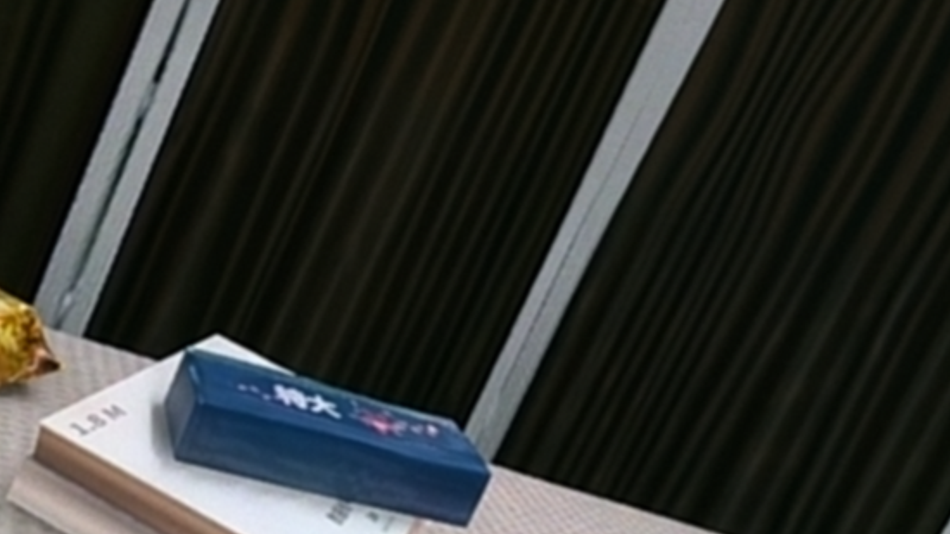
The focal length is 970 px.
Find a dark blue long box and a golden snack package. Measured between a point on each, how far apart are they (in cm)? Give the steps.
Dark blue long box: at (313, 419), depth ≈ 47.5 cm
Golden snack package: at (7, 341), depth ≈ 51.9 cm
Gap in the image plane ≈ 16.9 cm
Depth gap = 51.9 - 47.5 = 4.4 cm
Total distance = √(gap in the image plane² + depth gap²) = √(16.9² + 4.4²) = 17.5 cm
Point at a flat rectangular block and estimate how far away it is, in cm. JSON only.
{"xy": [221, 526], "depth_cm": 41.4}
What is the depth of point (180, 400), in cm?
46.8
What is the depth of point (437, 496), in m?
0.496
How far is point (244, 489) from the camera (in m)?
0.450
